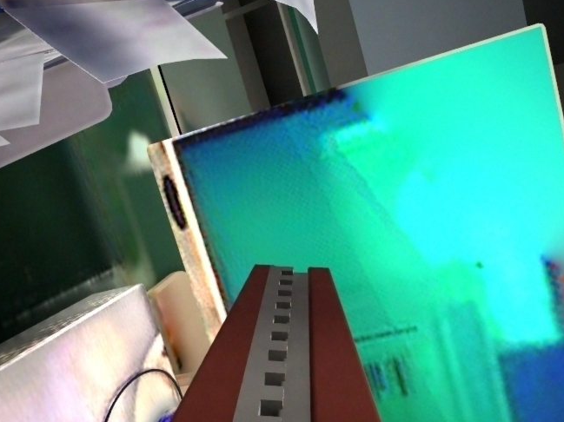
does the camera sit more than 0.031 m from the box near (70,28)
Answer:
yes
Would the point at (560,347) be more than 0.55 m from the camera in this shot?
Answer:
no
Compare the point at (260,149) with the point at (146,39): which one is closer to the camera? Tell me briefly.
Answer:
Closer: the point at (146,39)
